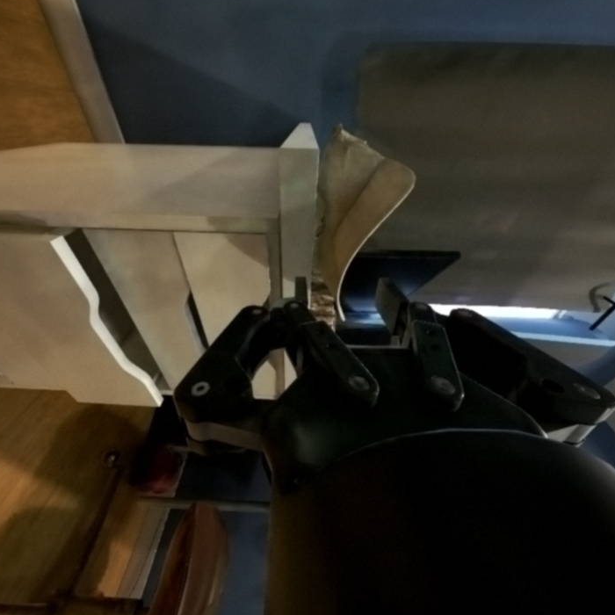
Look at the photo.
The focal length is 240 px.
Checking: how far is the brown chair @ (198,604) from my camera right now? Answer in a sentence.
The brown chair @ (198,604) lies at roughly 721 mm from the camera.
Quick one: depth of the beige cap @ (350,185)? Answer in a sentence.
The estimated depth of the beige cap @ (350,185) from the camera is 223 mm.
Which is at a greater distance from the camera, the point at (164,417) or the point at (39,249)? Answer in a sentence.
Measured from the camera, the farther of the point at (164,417) and the point at (39,249) is the point at (164,417).
